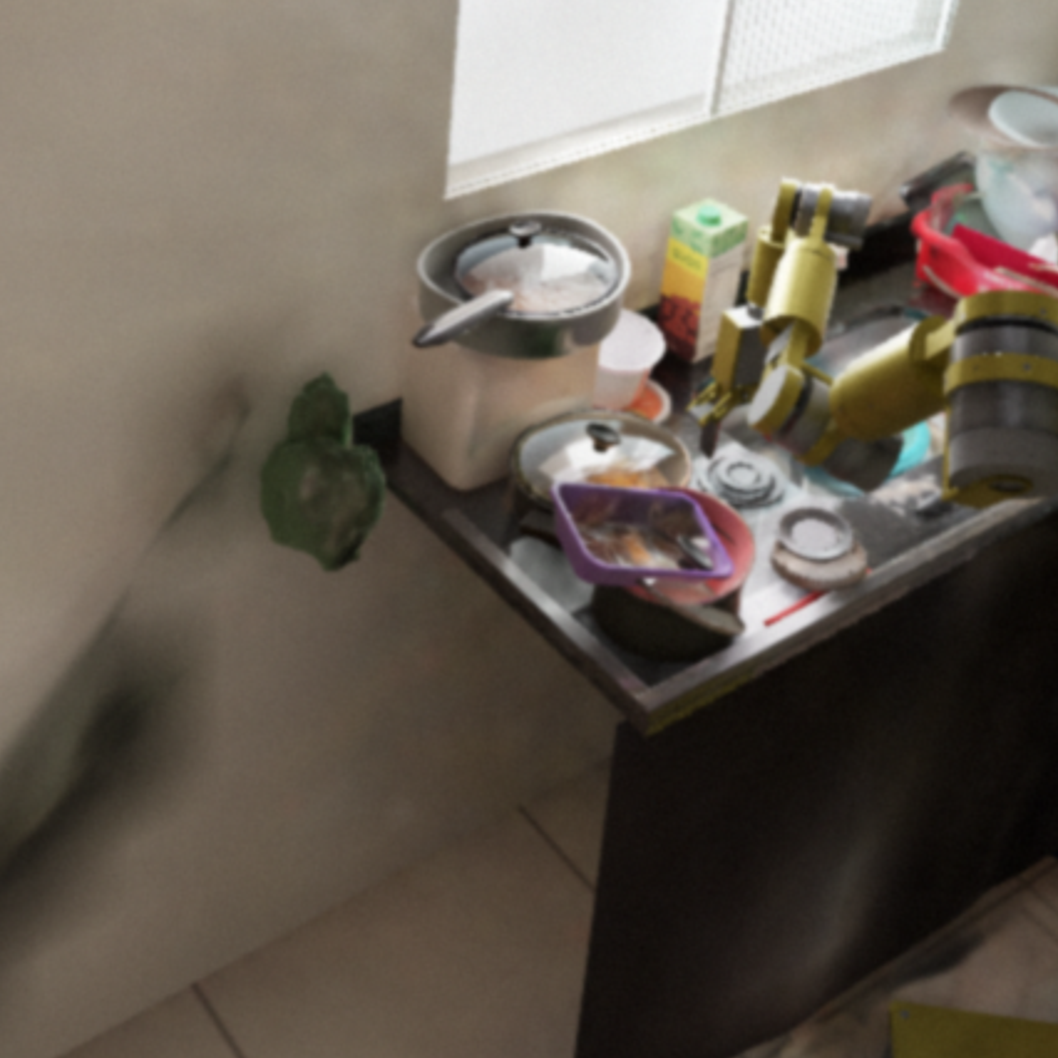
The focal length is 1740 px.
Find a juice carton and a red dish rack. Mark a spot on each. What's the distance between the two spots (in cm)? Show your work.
Juice carton: pixel (686, 291), depth: about 235.2 cm
Red dish rack: pixel (974, 271), depth: about 249.9 cm
Gap across the image: about 43.2 cm
Depth gap = 249.9 - 235.2 = 14.7 cm
Distance = sqrt(gap across the image^2 + depth gap^2) = sqrt(43.2^2 + 14.7^2) = 45.6 cm
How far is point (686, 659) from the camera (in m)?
1.91
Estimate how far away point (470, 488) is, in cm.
213.0
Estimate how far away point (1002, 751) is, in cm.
246.6
